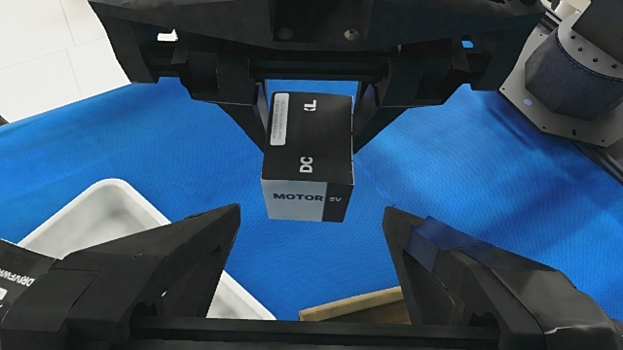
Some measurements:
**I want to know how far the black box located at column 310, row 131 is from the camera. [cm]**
18.9 centimeters, roughly.

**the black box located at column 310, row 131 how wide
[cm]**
Approximately 4.7 centimeters.

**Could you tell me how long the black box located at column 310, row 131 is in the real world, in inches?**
I'd say 3.0 inches.

